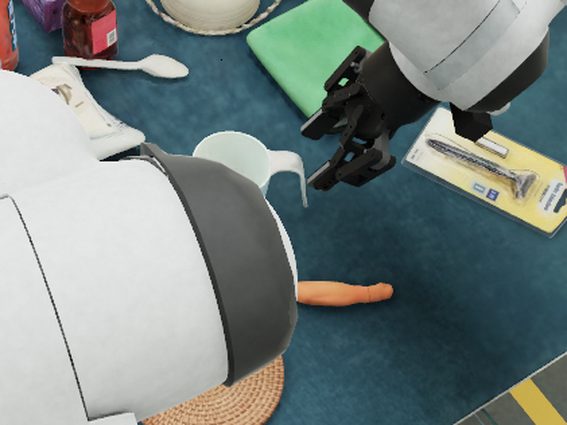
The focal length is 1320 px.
What is the distance between the camera and the yellow razor package seen at [453, 162]? Round it. 1.5m.
how far the yellow razor package seen at [453, 162] from point [22, 320]
Round it. 1.0m.
Distance, point [402, 34] to point [521, 328]? Round it. 0.4m.
